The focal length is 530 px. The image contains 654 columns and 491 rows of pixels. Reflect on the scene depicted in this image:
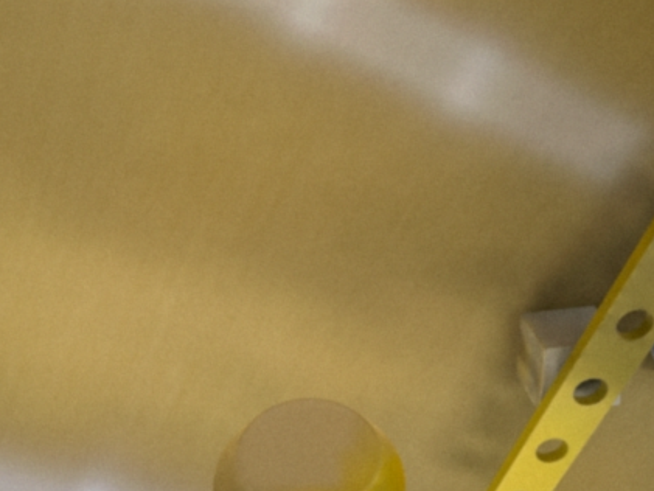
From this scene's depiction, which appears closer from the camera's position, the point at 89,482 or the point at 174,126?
the point at 174,126

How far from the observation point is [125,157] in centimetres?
18.3

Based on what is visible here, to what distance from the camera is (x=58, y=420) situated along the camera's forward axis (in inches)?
9.13

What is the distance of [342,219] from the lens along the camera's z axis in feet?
0.642

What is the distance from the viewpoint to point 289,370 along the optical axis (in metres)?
0.224

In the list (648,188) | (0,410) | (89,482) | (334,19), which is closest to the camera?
(334,19)

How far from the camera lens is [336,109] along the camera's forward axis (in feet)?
0.586

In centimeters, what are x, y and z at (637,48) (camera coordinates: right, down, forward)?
(10.0, -6.3, 17.4)

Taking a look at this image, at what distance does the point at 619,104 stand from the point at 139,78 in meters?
0.160

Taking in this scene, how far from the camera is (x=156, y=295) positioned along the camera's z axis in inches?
8.14

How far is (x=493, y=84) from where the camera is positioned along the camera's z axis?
177mm

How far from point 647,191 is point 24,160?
222mm

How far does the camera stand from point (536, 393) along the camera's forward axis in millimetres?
206

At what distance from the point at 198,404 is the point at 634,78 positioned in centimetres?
20.8

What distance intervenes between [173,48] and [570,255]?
0.161 metres

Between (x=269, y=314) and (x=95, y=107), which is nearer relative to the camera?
(x=95, y=107)

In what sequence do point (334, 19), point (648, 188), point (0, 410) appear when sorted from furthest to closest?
point (0, 410) > point (648, 188) > point (334, 19)

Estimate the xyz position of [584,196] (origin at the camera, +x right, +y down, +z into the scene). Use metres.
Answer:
(0.094, -0.018, 0.195)

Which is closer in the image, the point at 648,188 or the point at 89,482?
the point at 648,188

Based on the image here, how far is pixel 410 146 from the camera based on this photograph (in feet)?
0.607

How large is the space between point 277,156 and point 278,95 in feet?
0.068

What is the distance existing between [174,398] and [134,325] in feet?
0.130

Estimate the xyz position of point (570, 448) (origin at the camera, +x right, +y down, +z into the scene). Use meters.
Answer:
(0.093, 0.078, 0.206)
